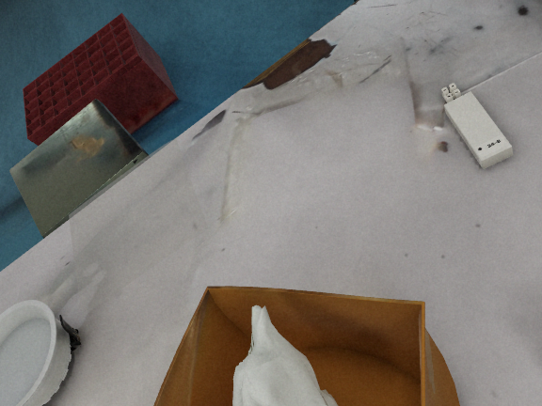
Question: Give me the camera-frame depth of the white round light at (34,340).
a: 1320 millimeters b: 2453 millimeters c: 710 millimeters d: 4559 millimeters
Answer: c

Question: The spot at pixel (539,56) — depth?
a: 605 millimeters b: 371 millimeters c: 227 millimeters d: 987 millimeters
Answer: a

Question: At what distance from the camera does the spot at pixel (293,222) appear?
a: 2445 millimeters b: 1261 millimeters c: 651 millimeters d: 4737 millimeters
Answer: c

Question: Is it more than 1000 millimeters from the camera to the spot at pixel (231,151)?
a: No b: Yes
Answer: a

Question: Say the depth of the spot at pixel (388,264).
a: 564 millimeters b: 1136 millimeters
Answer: a

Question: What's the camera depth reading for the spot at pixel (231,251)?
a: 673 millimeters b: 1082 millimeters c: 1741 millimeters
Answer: a

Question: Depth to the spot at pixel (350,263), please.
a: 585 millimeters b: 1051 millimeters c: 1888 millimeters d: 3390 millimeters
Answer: a

